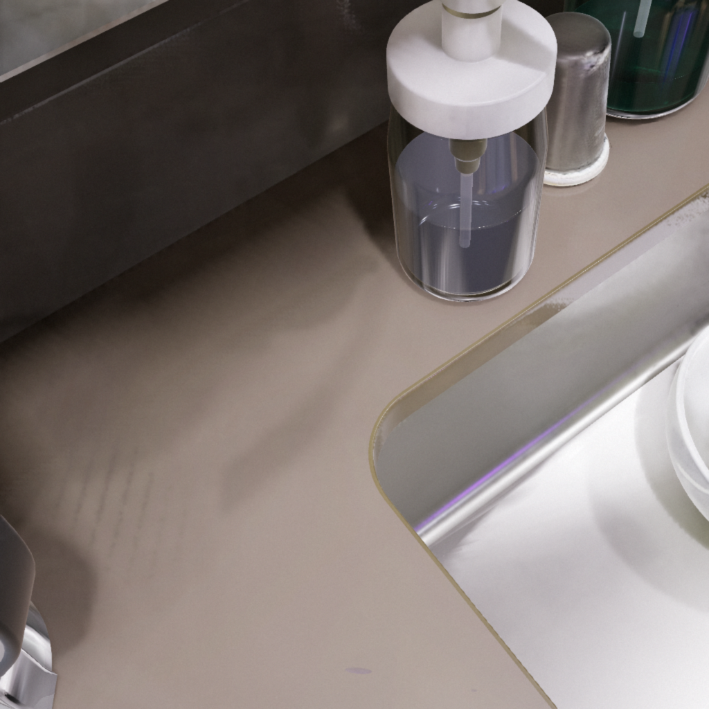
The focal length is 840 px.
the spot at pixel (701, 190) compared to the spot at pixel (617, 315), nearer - The spot at pixel (701, 190)
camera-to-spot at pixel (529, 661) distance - 46.6 cm
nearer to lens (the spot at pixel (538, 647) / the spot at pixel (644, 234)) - The spot at pixel (644, 234)
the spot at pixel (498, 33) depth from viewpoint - 27.9 cm
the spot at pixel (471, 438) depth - 47.0 cm
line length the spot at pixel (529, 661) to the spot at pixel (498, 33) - 33.7 cm
